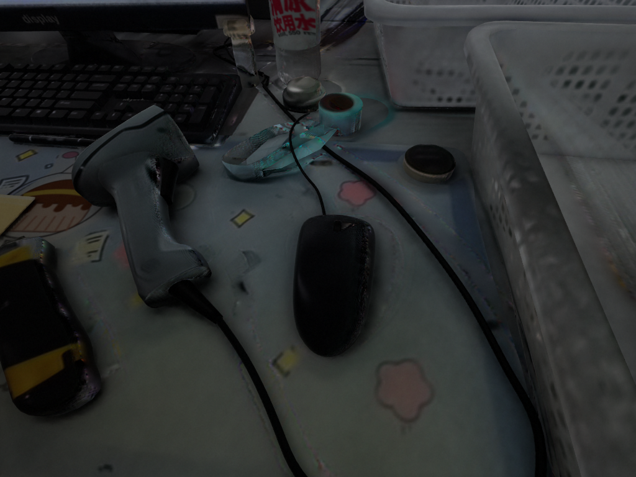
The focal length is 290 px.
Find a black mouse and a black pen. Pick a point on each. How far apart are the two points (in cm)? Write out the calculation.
Black mouse: pixel (338, 270), depth ≈ 19.1 cm
Black pen: pixel (71, 142), depth ≈ 32.5 cm
Offset in the image plane ≈ 32.1 cm
Depth offset = 32.5 − 19.1 = 13.4 cm
Straight-line distance = √(offset in the image plane² + depth offset²) = √(32.1² + 13.4²) = 34.8 cm
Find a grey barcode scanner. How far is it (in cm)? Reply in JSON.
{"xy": [143, 145], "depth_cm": 24.4}
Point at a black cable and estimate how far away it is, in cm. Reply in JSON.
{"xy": [530, 410], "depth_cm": 15.6}
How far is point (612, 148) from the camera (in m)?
0.294
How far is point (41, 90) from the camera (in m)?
0.368
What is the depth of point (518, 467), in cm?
15.5
